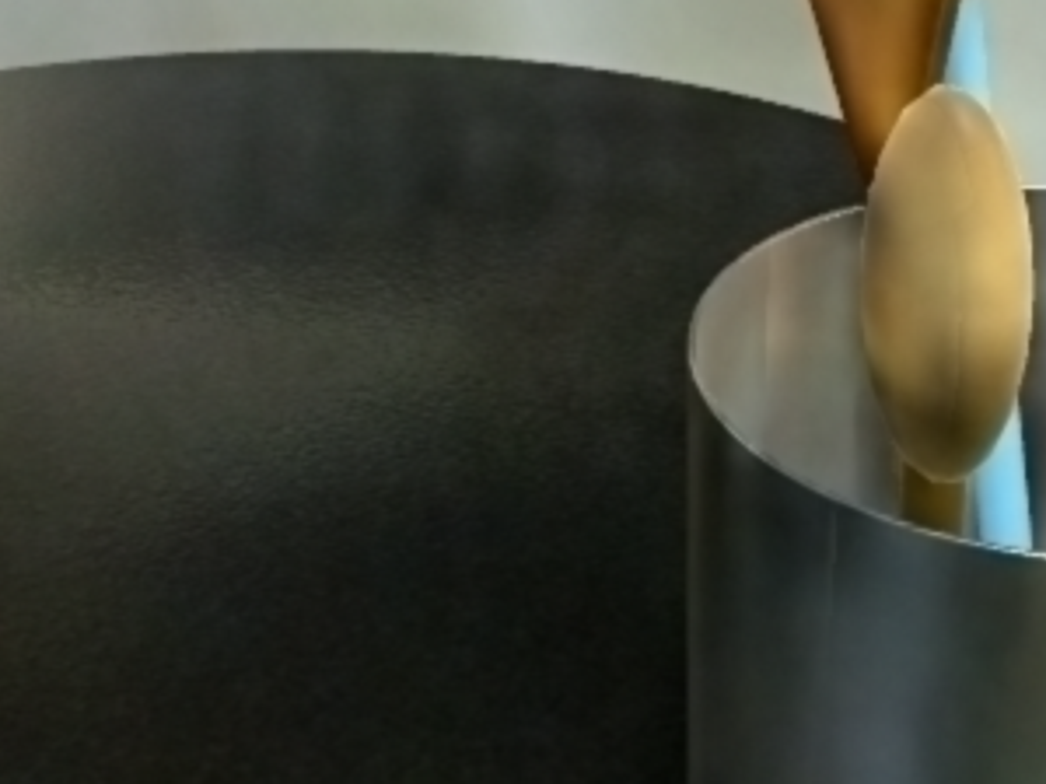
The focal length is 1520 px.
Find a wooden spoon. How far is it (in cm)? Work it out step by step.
Pixel: (967, 369)
Endpoints: (860, 309), (1032, 309)
Size in pixels = 1032 − 860 = 172 px
Actual size ≈ 2.2 cm
Distance = focal length × actual size ÷ size in pixels = 1520 × 2.2 ÷ 172 = 19.4 cm
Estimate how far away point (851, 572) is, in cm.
22.7
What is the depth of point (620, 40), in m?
1.098
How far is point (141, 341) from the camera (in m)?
0.617
